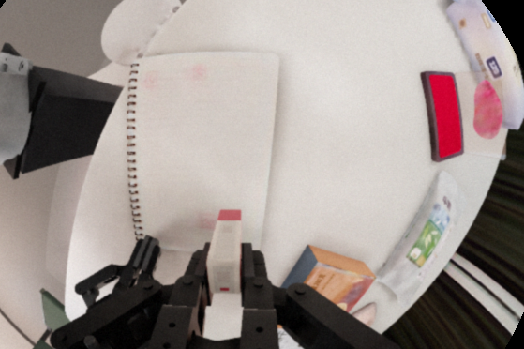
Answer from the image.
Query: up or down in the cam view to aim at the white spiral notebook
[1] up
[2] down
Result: 1
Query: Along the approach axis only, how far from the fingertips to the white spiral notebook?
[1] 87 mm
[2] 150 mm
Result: 1
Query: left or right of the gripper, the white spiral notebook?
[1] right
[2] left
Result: 2
